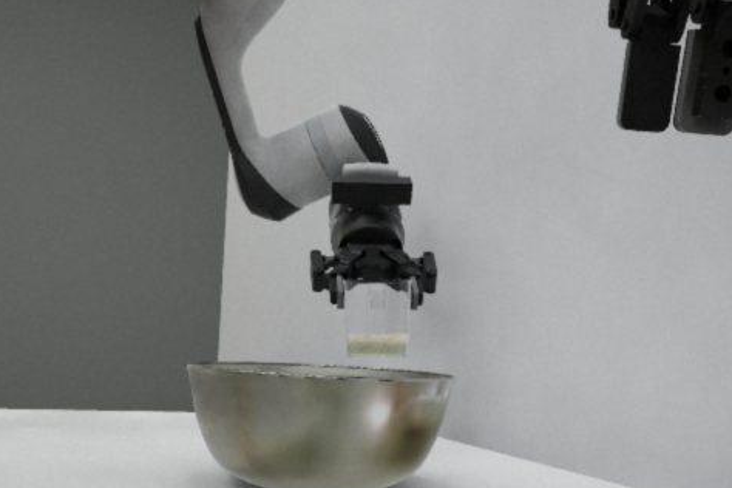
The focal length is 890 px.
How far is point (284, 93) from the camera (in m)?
1.760
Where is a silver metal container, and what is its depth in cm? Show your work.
Location: (382, 425)
Opposite edges: (197, 423), (438, 434)
Span in the image = √((438 − 197)² + (434 − 423)²) = 241 px
True span ≈ 18.0 cm
Distance from the camera = focal length × true span / span in the image = 890 × 18.0 / 241 = 66.5 cm
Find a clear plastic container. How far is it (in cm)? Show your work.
Location: (389, 326)
Opposite edges: (376, 279), (376, 356)
Span in the image = 356 − 279 = 77 px
True span ≈ 7.7 cm
Distance from the camera = focal length × true span / span in the image = 890 × 7.7 / 77 = 89.0 cm
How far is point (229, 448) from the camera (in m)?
0.650
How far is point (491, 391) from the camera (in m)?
1.019
